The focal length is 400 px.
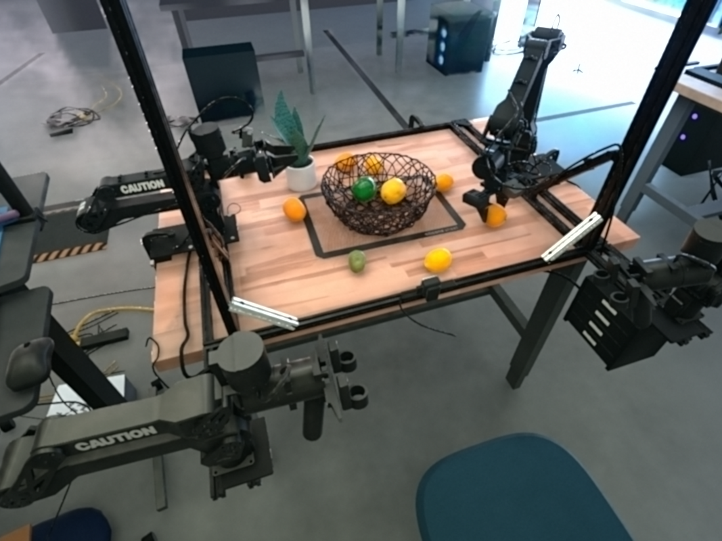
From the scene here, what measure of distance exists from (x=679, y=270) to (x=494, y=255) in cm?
39.3

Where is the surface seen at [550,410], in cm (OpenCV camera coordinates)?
(75.2, 55.5, 160.4)

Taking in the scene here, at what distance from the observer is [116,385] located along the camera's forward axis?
5.191 ft

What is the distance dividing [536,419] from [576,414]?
0.534ft

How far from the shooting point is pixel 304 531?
132.4 centimetres

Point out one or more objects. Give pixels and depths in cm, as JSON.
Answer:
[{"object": "dark brown wire basket", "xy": [344, 220], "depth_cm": 104.5}, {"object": "green plant", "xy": [306, 164], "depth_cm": 122.5}, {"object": "computer mouse", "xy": [33, 361], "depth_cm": 67.7}]

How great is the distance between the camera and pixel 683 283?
0.71 meters

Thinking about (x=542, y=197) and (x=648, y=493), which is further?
(x=648, y=493)

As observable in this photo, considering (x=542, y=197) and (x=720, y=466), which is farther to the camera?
(x=720, y=466)

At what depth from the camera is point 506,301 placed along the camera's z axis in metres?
1.58

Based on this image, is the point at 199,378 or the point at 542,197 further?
the point at 542,197

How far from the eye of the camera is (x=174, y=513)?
1368mm

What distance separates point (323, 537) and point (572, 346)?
51.02 inches

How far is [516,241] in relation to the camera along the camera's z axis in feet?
3.51

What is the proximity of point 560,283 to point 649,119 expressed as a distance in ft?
1.86

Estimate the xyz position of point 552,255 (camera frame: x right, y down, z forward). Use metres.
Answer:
(0.463, -0.035, 0.977)

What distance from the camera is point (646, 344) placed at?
0.93 m

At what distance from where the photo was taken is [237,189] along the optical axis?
1267 mm
